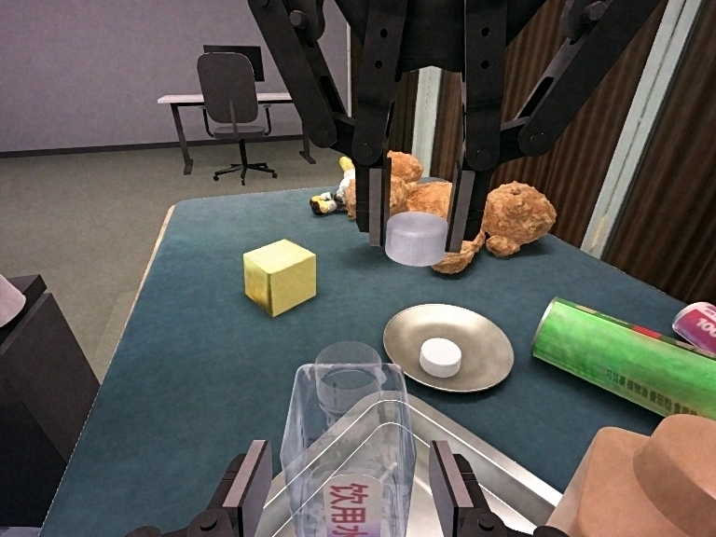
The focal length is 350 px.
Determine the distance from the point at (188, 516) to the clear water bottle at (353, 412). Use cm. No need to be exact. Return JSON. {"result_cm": 20}
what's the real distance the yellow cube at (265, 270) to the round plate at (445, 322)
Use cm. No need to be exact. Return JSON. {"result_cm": 22}
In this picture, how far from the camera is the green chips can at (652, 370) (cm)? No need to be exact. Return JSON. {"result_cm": 28}
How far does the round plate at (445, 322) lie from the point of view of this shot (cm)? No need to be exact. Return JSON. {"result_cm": 41}
